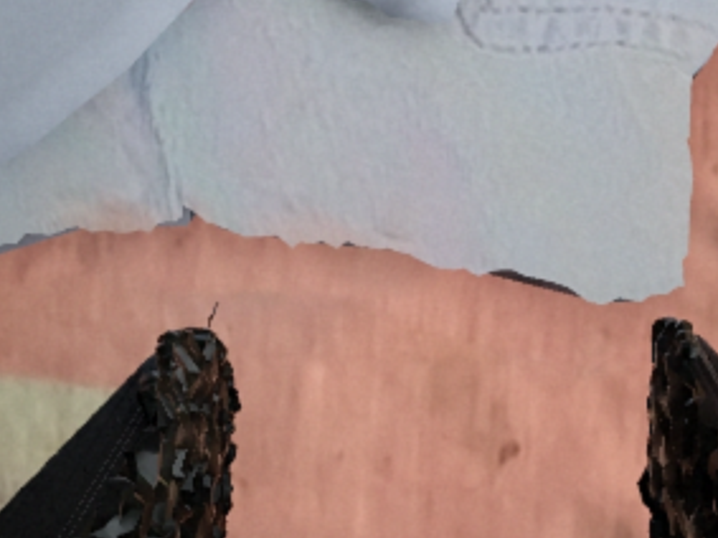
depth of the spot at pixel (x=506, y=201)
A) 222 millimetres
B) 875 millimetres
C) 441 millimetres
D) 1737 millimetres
A
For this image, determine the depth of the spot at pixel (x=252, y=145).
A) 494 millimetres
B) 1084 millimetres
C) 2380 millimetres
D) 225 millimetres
D
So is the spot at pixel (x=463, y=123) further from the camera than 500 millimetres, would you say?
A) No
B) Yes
A
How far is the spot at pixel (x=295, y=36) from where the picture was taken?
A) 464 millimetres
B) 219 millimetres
B
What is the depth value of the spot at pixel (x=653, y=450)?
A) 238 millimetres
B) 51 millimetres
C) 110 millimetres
C
